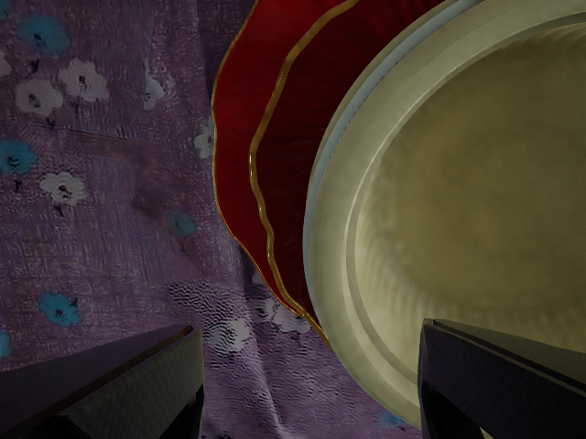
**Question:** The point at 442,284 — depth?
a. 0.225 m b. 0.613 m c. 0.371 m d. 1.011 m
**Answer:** a. 0.225 m

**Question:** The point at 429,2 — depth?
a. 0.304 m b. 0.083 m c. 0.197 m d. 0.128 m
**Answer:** c. 0.197 m

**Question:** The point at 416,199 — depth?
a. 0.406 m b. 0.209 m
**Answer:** b. 0.209 m

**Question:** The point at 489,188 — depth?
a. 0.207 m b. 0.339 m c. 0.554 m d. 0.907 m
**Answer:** a. 0.207 m

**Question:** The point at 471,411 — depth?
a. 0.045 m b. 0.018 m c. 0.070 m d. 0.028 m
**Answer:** c. 0.070 m

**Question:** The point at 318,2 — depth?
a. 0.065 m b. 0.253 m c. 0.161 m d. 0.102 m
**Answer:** b. 0.253 m

